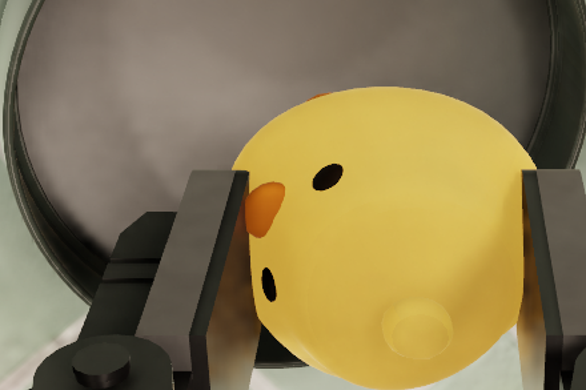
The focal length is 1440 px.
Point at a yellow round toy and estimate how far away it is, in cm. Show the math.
Location: (410, 298)
Opposite edges: (361, 385), (392, 86)
Span in pixels = sqrt((392 - 361)^2 + (385 - 86)^2) = 301 px
True span ≈ 3.4 cm
Distance = focal length * true span / span in pixels = 1440 * 3.4 / 301 = 16.3 cm
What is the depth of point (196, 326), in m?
0.135
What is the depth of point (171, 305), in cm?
13.9
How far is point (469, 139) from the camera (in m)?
0.161
